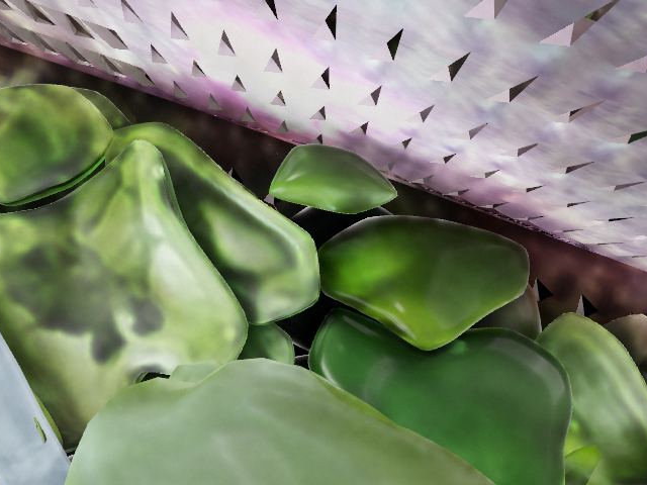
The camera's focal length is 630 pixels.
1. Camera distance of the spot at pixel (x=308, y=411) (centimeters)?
7.4 centimeters
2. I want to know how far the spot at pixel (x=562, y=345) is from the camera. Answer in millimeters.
268 millimeters
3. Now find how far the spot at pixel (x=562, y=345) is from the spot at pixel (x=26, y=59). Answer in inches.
11.0 inches
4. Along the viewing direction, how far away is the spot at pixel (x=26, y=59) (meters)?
0.297 meters
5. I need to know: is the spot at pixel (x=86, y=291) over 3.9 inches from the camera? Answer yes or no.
Yes
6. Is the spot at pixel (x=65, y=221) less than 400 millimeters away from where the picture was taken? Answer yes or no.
Yes
